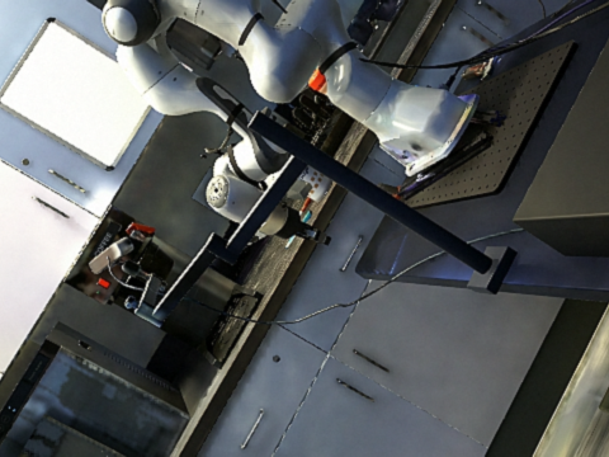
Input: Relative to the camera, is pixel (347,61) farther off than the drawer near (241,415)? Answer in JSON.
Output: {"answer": false}
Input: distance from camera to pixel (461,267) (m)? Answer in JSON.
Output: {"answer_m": 1.17}
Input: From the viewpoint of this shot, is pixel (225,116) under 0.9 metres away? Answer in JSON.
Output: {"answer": false}
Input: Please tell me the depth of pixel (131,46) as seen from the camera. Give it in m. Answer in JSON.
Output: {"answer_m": 1.42}
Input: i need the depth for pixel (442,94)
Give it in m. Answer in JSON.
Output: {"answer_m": 1.37}
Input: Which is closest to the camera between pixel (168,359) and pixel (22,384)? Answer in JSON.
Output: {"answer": "pixel (22,384)"}
